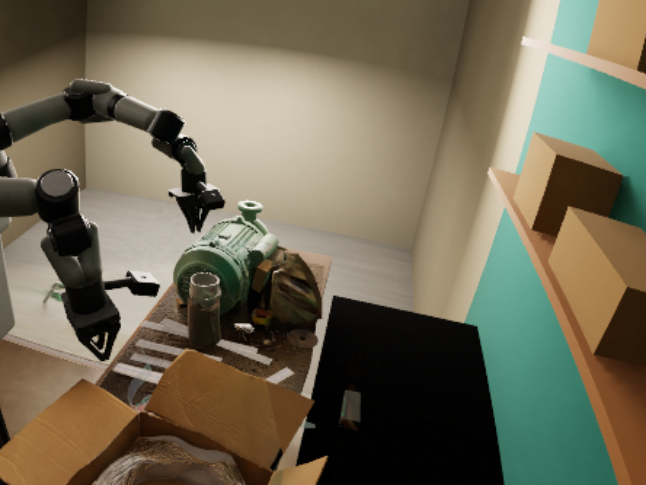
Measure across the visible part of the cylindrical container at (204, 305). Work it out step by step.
True span ≈ 18.9 cm
Edges: (204, 272), (204, 346)
Span in the image = 346 - 272 = 74 px
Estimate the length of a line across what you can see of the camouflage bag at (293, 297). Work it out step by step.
True span ≈ 19.9 cm
Edges: (293, 251), (293, 323)
Span in the image = 323 - 251 = 72 px
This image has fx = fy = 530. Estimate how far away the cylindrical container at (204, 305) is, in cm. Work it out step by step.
Depth = focal length · true span / span in the image = 530 · 18.9 / 74 = 135.4 cm
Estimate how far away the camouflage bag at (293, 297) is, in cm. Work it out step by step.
Depth = focal length · true span / span in the image = 530 · 19.9 / 72 = 146.5 cm
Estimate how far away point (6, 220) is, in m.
1.06
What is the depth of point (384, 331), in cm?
184.7
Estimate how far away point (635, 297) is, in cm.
62.5
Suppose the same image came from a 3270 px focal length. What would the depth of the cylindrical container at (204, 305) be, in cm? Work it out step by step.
Depth = focal length · true span / span in the image = 3270 · 18.9 / 74 = 835.2 cm
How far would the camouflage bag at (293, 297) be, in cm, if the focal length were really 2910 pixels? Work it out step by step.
Depth = focal length · true span / span in the image = 2910 · 19.9 / 72 = 804.3 cm
